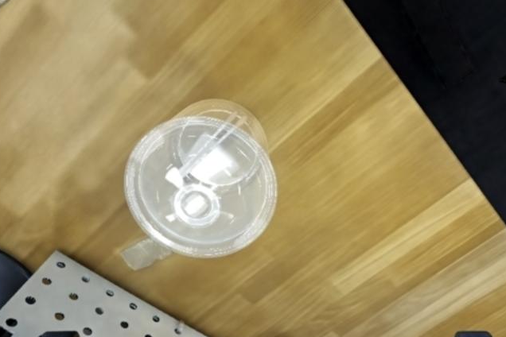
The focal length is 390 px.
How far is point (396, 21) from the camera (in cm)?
96.8
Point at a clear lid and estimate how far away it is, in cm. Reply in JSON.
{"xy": [227, 171], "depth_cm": 22.4}
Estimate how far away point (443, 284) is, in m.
0.39
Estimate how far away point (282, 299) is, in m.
0.40
